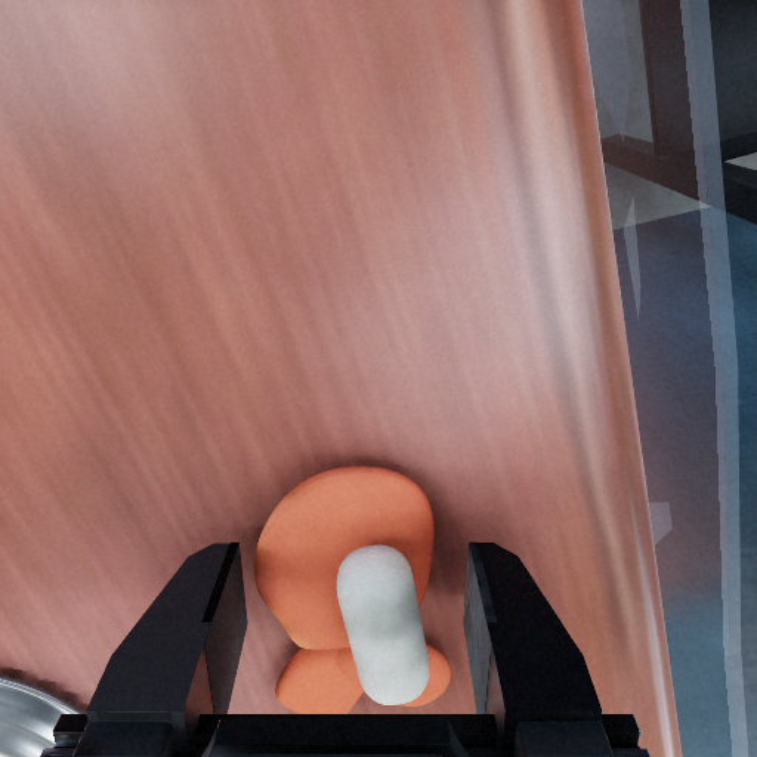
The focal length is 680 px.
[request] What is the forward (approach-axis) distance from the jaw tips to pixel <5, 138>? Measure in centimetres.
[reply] 0.7
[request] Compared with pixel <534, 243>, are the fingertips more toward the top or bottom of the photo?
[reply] bottom
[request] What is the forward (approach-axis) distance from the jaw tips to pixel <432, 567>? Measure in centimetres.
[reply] 0.6
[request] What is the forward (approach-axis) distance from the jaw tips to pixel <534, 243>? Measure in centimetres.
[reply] 0.6
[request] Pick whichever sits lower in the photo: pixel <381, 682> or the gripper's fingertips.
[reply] pixel <381, 682>
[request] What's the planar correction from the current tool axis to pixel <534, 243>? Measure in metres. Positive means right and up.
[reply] (+0.035, +0.076)
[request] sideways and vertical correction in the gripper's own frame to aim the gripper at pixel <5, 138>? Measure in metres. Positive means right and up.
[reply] (-0.062, +0.095)
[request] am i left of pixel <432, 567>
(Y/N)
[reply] Y
